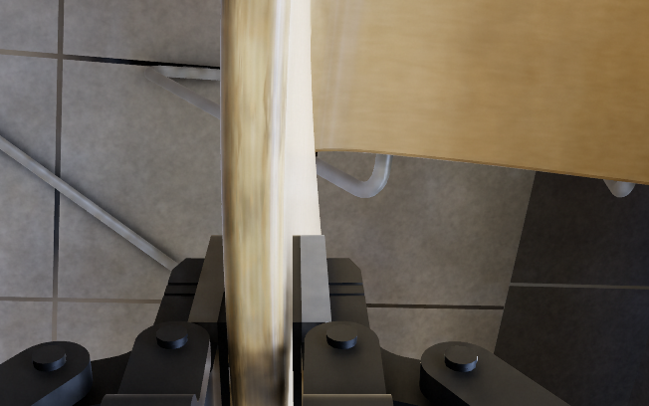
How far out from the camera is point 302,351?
141mm

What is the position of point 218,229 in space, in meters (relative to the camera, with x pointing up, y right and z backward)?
(-0.032, -0.130, -1.033)

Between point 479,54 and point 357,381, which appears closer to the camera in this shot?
point 357,381

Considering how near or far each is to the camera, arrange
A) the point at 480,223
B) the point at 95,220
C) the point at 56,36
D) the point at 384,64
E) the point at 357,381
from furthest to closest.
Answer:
the point at 480,223
the point at 95,220
the point at 56,36
the point at 384,64
the point at 357,381

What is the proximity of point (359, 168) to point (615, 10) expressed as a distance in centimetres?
51.9

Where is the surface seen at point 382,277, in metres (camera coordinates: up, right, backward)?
(-0.097, 0.076, -1.108)

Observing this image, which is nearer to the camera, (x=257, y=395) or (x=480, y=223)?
(x=257, y=395)

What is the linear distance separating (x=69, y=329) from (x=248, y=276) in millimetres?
974

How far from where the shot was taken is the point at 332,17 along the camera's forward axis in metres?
0.523

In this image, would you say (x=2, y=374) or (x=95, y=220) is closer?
(x=2, y=374)

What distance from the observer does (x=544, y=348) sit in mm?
1208

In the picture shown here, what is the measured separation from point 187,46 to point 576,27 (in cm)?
50.6

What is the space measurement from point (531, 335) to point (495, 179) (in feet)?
0.823

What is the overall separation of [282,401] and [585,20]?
0.472 m

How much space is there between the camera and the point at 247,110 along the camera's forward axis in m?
0.114

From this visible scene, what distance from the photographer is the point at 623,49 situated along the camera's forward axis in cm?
56.3

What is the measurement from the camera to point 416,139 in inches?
22.53

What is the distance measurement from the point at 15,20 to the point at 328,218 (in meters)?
0.431

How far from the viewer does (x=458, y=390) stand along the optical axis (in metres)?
0.123

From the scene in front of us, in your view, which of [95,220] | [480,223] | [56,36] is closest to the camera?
[56,36]

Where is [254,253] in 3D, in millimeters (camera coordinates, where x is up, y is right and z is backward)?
(-7, -10, -125)

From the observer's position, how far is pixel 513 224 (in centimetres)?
112.1

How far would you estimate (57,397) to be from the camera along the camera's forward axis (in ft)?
0.403
